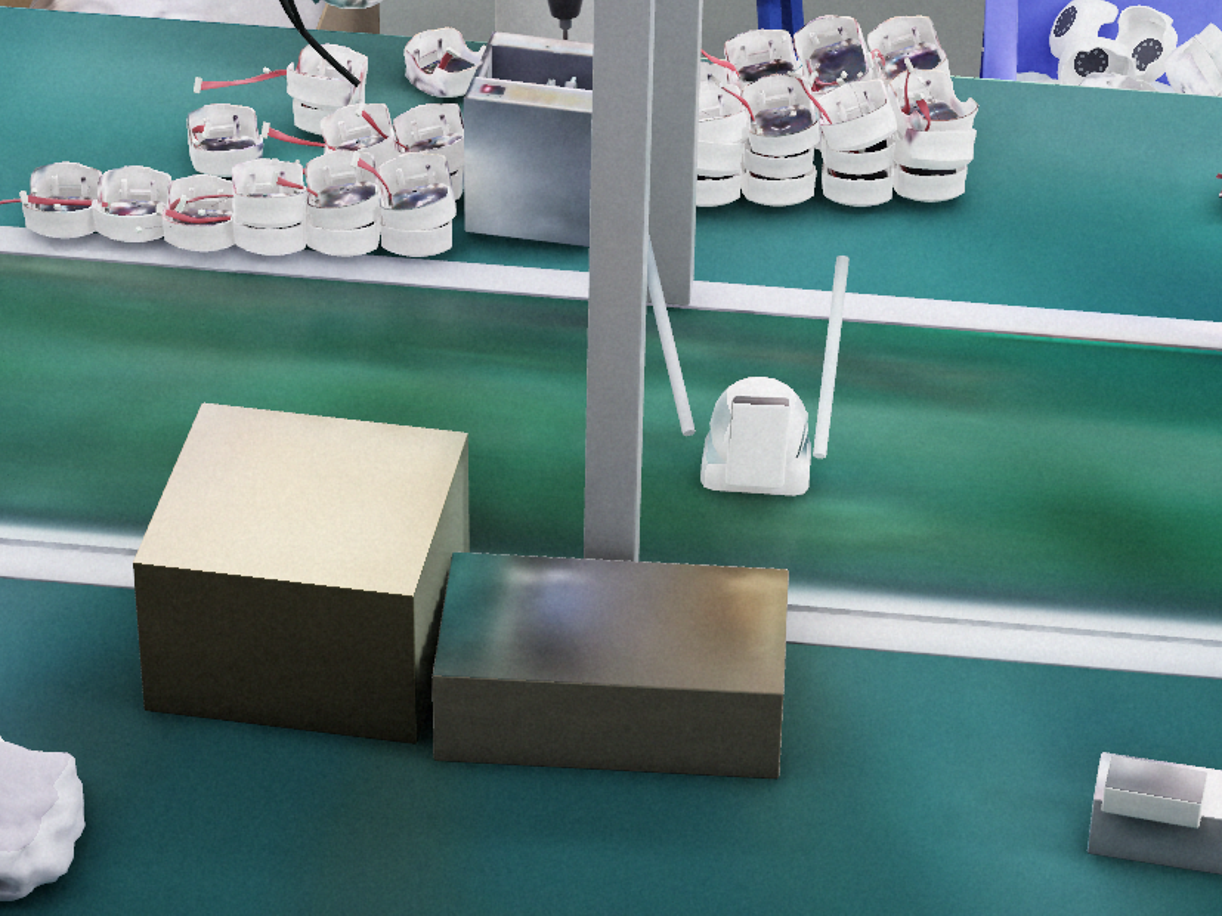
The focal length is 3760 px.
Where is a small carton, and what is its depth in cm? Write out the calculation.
Pixel: (579, 628)
Opposite edges: (436, 656), (784, 674)
Size in pixels = √((784 - 436)² + (674 - 656)²) = 348 px
Real size ≈ 26.8 cm
Depth = focal length · real size / size in pixels = 3760 · 26.8 / 348 = 289.6 cm
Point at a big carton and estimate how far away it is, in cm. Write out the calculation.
Pixel: (303, 602)
Opposite edges: (280, 726), (318, 416)
Size in pixels = √((318 - 280)² + (726 - 416)²) = 312 px
Real size ≈ 25.4 cm
Depth = focal length · real size / size in pixels = 3760 · 25.4 / 312 = 306.1 cm
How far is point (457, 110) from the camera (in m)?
3.585
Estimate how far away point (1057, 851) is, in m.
2.856
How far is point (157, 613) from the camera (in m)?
2.902
